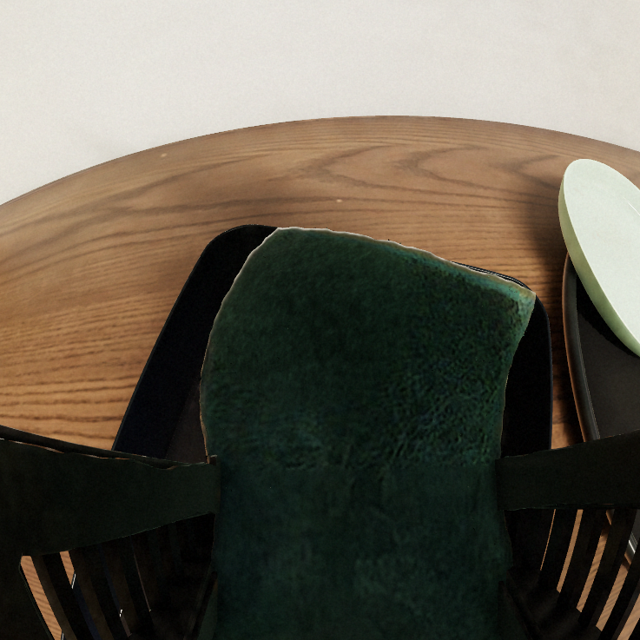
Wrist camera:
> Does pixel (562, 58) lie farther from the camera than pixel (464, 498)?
yes
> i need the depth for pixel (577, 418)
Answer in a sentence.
The photo places pixel (577, 418) at a depth of 6.4 in.
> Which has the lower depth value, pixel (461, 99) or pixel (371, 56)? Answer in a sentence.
Measured from the camera, the closer of pixel (461, 99) and pixel (371, 56) is pixel (371, 56).
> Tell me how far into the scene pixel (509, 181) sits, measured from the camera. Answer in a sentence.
Measured from the camera, pixel (509, 181) is 10.6 in away.
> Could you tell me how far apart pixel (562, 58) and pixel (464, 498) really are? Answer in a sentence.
The Euclidean distance from pixel (562, 58) to pixel (464, 498) measures 18.2 in.
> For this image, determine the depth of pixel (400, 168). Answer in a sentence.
From where the picture was taken, pixel (400, 168) is about 10.9 in away.
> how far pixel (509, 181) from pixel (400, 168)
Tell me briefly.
Straight-line distance, pixel (509, 181) to pixel (400, 168): 4.2 in.
